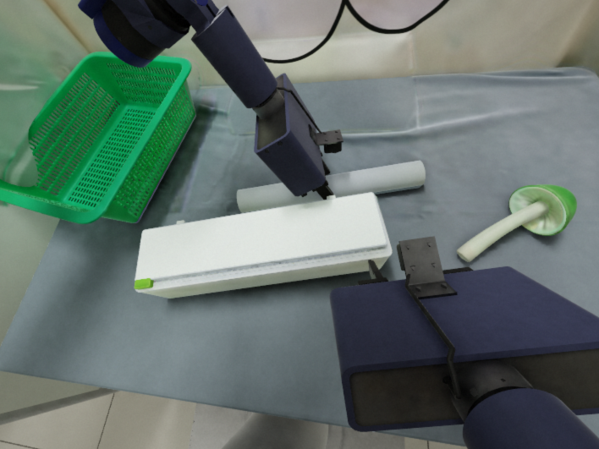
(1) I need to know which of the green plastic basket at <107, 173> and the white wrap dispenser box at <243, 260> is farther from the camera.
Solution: The green plastic basket
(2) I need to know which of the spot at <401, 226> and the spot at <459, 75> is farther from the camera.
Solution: The spot at <459, 75>
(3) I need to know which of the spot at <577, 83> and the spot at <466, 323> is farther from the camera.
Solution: The spot at <577, 83>
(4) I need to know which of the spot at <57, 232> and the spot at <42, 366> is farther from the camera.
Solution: The spot at <57, 232>
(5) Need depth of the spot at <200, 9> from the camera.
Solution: 8.7 inches
